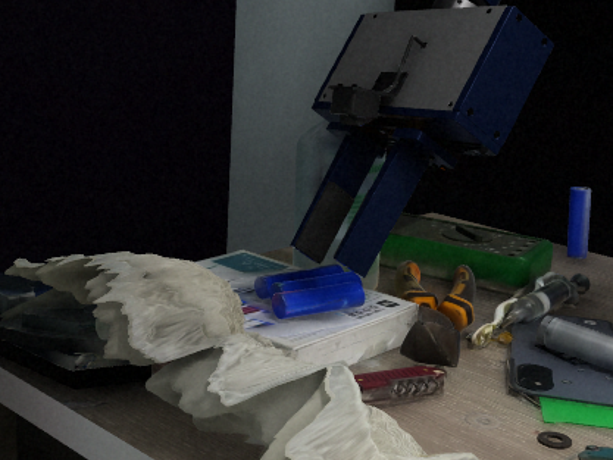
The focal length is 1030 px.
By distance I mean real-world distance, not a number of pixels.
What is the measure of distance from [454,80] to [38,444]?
1.241 ft

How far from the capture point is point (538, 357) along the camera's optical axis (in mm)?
721

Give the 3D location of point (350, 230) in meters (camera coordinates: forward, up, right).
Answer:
(0.657, 0.000, 0.028)

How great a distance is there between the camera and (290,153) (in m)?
2.374

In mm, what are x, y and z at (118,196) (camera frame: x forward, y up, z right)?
(2007, 66, -372)

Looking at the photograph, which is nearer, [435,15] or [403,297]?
[435,15]

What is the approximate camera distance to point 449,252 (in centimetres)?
87.2

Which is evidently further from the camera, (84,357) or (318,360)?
(318,360)

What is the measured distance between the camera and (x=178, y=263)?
1.863 ft

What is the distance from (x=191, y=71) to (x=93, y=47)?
0.836 feet

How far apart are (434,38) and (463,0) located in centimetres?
4.0

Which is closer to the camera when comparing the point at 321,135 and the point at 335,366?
the point at 335,366

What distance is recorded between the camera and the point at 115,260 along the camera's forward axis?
566mm

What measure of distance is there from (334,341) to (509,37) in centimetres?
22.1

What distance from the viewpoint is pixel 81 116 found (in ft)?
6.231

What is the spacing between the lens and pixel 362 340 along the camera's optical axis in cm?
69.7

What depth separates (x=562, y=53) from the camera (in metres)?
2.258

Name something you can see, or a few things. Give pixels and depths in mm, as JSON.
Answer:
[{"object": "red handled knife", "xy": [429, 378], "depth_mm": 650}, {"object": "green sheet", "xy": [576, 415], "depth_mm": 642}]
